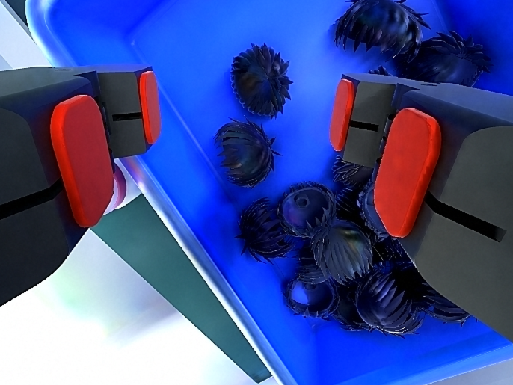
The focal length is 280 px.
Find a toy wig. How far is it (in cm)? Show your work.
Location: (264, 76)
Opposite edges: (233, 63), (290, 96)
Span in pixels = sqrt((290 - 233)^2 + (96 - 63)^2) = 66 px
Real span: about 5.3 cm
Distance from the camera = focal length * real span / span in pixels = 280 * 5.3 / 66 = 22.5 cm
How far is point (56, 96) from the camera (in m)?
0.065
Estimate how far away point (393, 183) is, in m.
0.081
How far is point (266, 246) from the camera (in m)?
0.258
